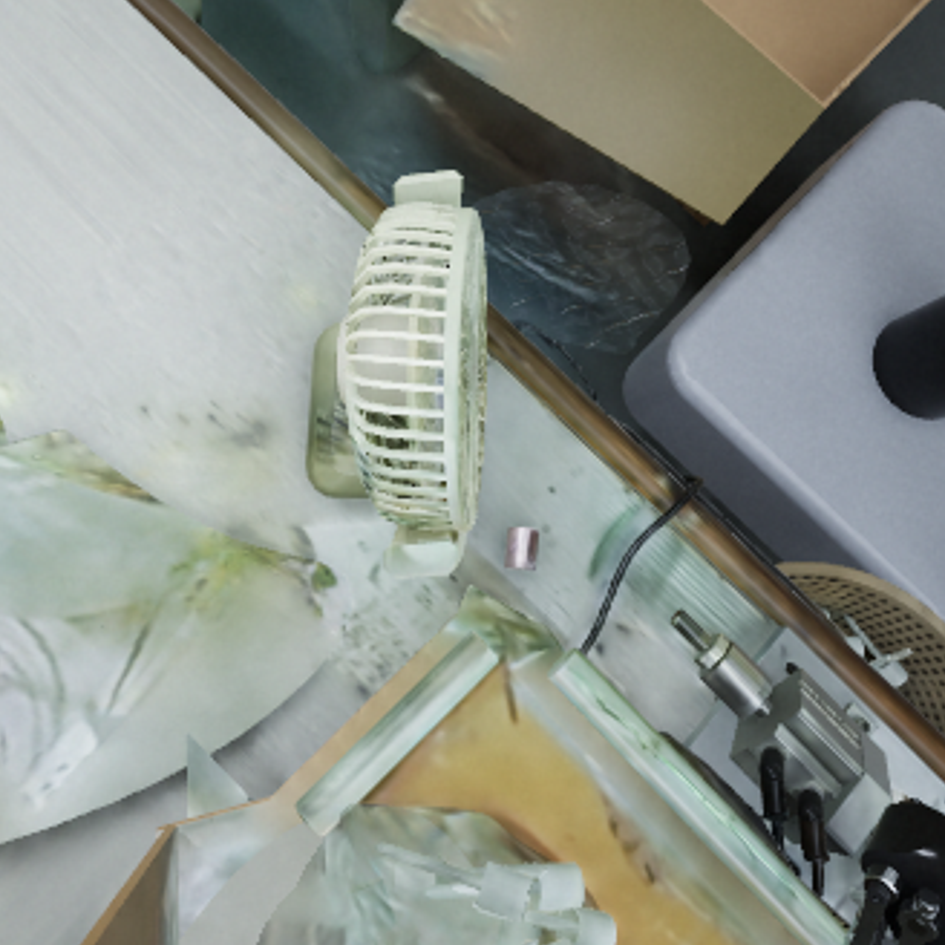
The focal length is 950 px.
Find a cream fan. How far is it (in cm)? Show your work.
Position in the image: (413, 450)
Opposite edges: (387, 572), (410, 175)
Size in the image = √((410 - 387)² + (572 - 175)²) = 398 px
True size ≈ 20.7 cm
Distance = focal length · true size / size in the image = 950 · 20.7 / 398 = 49.4 cm
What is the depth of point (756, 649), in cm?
61.4
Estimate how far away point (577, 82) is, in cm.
105.2
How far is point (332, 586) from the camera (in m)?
0.599
